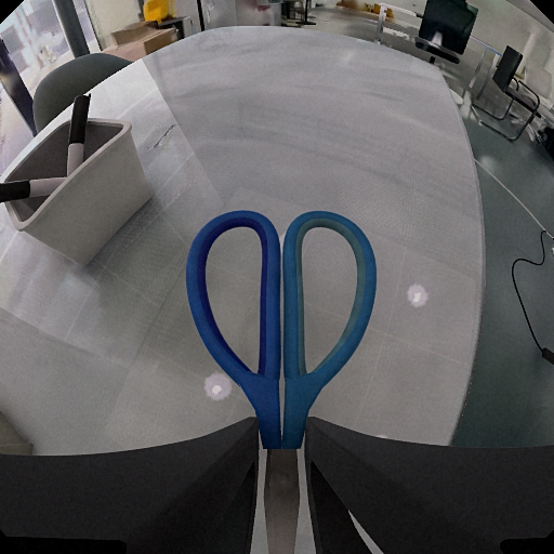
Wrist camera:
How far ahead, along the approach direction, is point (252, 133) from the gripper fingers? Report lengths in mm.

153 mm

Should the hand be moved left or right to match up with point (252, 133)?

left

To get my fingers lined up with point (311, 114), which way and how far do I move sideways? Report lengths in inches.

1.4 in right

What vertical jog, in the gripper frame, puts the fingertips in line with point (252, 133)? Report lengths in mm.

193 mm up

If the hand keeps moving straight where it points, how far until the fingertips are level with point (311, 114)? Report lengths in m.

0.169 m

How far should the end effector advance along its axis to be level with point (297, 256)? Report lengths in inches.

0.8 in

